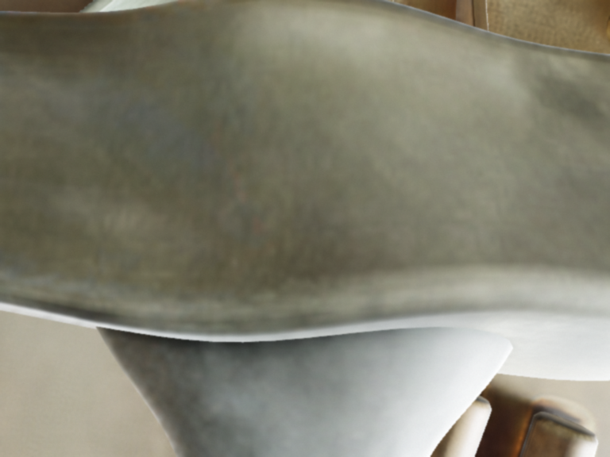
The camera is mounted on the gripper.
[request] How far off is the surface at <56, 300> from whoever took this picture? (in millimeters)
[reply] Roughly 53 mm.
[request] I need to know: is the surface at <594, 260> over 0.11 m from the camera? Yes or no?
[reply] no
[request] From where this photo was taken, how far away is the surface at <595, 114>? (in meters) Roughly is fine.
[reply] About 0.06 m.
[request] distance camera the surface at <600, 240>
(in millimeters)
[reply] Roughly 53 mm from the viewpoint.
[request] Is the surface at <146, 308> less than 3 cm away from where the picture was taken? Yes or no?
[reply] no
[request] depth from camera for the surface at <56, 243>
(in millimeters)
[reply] Its depth is about 53 mm.
